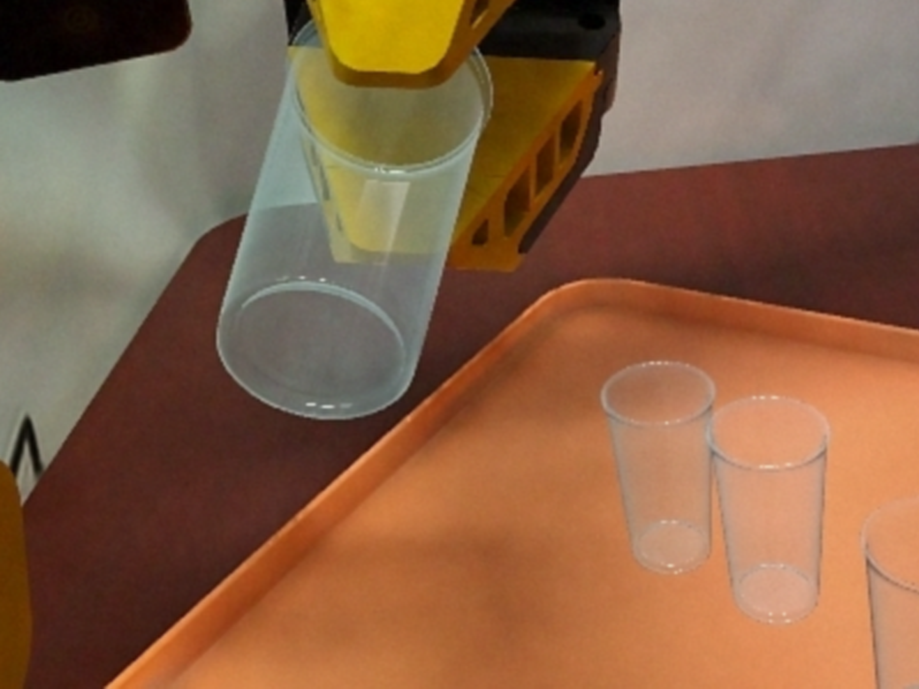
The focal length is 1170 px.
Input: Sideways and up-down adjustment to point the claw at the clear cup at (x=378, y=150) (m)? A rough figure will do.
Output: Centering the claw on the clear cup at (x=378, y=150) means moving it 0.02 metres to the left and 0.01 metres up.
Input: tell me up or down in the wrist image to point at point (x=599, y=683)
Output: In the gripper's camera frame, the direction toward point (x=599, y=683) is down.
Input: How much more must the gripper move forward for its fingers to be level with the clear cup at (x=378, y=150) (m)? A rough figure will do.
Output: The fingertips would draw even with the clear cup at (x=378, y=150) after a forward move of 0.08 metres.
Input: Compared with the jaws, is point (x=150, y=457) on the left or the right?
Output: Aligning the TCP with point (x=150, y=457) requires a shift to the left.
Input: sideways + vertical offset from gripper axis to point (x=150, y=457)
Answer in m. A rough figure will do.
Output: The in-plane displacement from the gripper axis to point (x=150, y=457) amounts to 0.14 metres to the left and 0.15 metres down.
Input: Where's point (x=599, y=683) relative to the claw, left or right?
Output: Horizontally, point (x=599, y=683) is offset from the gripper to the right.
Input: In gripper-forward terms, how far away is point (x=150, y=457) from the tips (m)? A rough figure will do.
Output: Moving straight along its axis, the tool tip reaches the level of point (x=150, y=457) after 0.34 metres.
